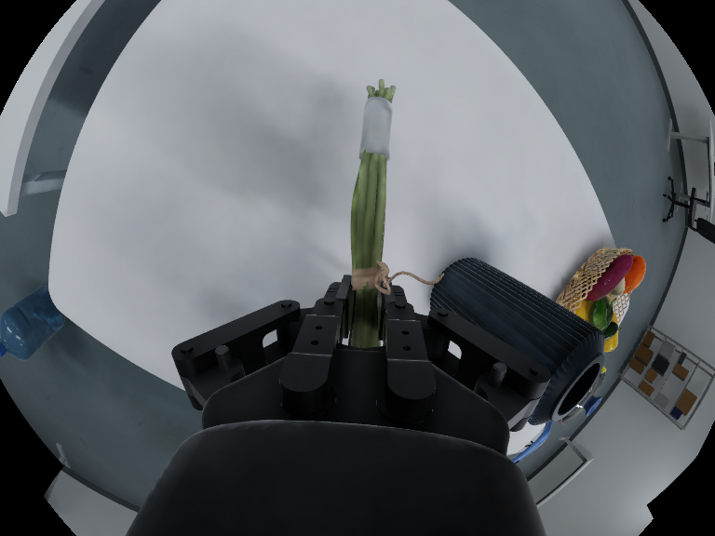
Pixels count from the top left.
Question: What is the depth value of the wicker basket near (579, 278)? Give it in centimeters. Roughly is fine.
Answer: That's 34 centimeters.

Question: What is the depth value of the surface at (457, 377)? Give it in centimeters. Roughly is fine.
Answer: That's 10 centimeters.

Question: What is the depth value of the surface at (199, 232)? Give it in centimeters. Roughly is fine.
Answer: That's 23 centimeters.

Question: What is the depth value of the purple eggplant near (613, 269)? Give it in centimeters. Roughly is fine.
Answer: That's 30 centimeters.

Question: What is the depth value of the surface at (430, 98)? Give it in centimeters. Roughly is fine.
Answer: That's 23 centimeters.

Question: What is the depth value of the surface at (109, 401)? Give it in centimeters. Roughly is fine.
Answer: That's 103 centimeters.

